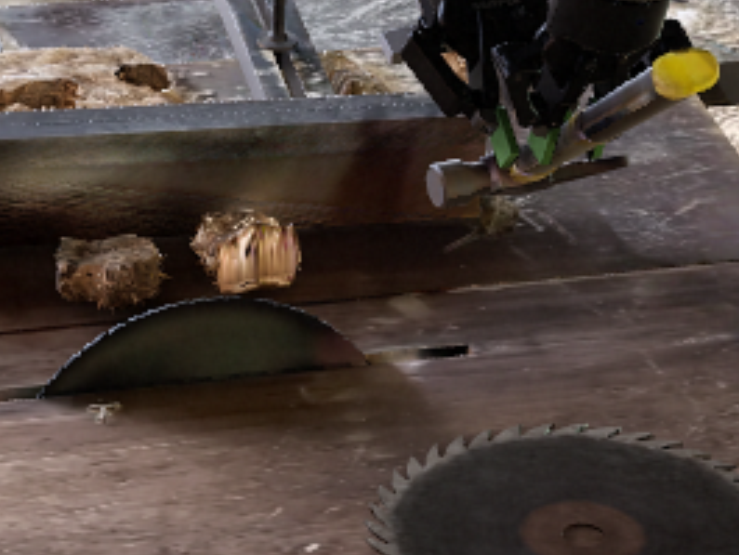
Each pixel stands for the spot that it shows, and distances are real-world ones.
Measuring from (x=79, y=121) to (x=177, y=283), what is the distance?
0.434ft

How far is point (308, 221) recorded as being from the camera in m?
3.398

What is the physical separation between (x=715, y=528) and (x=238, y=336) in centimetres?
35.9

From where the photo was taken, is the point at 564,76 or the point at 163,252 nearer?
the point at 564,76

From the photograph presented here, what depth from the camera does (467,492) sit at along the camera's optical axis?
3093mm

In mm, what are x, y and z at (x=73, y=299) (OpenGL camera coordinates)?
(-202, -15, -3291)

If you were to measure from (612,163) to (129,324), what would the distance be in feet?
1.129

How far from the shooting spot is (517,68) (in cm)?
306.1

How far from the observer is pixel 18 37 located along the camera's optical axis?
12.778 feet

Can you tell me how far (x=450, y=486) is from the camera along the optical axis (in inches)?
121.95

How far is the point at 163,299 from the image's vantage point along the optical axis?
330.1cm

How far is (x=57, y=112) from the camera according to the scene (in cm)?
334.9

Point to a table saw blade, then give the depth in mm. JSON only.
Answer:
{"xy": [154, 341], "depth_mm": 3189}

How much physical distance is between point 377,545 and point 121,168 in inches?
17.03

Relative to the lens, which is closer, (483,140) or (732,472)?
(732,472)

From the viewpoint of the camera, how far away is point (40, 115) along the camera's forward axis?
10.970 ft

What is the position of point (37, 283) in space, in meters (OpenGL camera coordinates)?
(-0.228, -0.004, -3.313)
